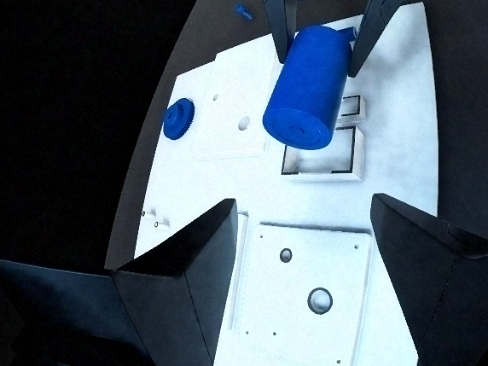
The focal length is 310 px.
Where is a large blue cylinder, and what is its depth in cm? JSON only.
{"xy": [316, 68], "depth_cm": 13.3}
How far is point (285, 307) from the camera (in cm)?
23.6
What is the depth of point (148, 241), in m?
0.388
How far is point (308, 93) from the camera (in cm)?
12.7
